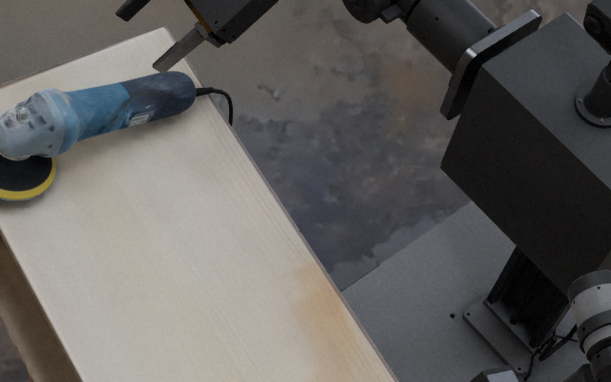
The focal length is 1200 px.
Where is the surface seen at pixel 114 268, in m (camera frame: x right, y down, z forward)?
(-0.243, 0.099, 1.529)

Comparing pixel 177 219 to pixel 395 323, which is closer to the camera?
pixel 177 219

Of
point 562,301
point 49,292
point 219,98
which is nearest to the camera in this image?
point 49,292

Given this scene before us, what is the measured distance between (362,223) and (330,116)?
1.056ft

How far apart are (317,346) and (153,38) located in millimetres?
517

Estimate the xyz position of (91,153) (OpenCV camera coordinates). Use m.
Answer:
(-0.287, -0.050, 1.611)

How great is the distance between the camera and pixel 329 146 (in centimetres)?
303.7

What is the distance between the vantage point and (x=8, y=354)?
8.600 ft

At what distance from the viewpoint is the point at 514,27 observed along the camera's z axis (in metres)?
1.683

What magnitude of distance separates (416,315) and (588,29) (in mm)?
1061

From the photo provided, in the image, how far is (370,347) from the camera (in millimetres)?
1535

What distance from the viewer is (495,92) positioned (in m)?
1.620

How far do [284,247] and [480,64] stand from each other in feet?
1.260

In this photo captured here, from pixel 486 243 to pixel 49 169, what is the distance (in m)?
1.220

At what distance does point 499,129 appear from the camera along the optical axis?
1653 mm

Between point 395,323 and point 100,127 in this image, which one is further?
point 395,323

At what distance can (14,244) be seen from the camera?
4.995 feet

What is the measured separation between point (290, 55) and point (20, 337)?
1561 mm

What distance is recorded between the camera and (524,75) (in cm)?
161.5

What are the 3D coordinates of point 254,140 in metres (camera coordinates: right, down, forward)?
(-0.128, -0.126, 3.016)

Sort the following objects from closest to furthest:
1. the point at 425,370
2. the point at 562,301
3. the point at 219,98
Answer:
the point at 562,301
the point at 425,370
the point at 219,98

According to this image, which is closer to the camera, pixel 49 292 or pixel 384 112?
pixel 49 292

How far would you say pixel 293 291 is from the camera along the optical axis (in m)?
1.556
